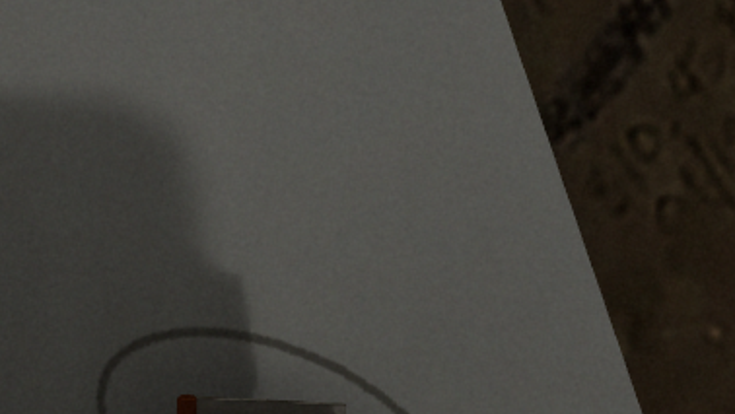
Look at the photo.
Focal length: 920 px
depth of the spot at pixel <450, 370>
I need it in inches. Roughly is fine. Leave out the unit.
6

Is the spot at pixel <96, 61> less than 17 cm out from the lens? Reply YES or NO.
YES

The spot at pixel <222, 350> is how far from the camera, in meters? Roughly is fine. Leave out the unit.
0.14

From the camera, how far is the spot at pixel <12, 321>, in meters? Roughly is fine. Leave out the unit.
0.13

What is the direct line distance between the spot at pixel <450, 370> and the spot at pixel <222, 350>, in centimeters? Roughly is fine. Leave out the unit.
3

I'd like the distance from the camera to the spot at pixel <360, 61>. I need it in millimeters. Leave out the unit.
134

